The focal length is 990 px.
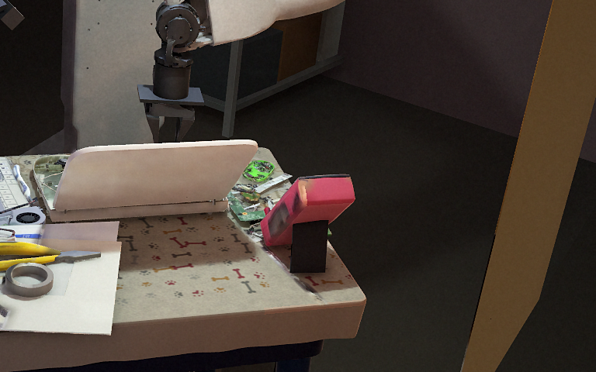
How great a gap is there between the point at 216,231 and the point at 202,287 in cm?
15.8

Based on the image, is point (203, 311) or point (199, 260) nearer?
point (203, 311)

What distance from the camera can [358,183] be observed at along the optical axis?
11.179 ft

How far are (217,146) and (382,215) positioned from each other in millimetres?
1935

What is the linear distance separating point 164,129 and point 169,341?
2.394m

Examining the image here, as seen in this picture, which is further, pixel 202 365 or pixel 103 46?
pixel 103 46

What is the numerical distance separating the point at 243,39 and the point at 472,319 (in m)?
1.341

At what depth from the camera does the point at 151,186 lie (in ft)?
4.586

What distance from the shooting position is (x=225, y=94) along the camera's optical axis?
11.857ft

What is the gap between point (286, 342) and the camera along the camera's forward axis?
4.402 ft

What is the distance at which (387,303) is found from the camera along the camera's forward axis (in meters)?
2.733

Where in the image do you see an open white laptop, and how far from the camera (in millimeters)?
[101, 178], 1336 millimeters

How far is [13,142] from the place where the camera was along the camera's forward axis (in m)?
3.344

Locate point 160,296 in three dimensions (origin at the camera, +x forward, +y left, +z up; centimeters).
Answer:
(129.5, 18.0, -14.5)

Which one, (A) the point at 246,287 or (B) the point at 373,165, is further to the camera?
(B) the point at 373,165

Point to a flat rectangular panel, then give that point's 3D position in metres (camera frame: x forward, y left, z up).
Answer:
(64, 233), at (1.336, 0.316, -0.065)

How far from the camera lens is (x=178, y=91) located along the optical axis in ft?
5.141

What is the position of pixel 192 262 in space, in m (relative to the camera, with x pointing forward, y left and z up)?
(1.383, 0.148, -0.107)

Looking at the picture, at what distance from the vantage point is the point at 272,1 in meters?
1.583

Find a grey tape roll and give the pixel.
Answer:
(13, 287)
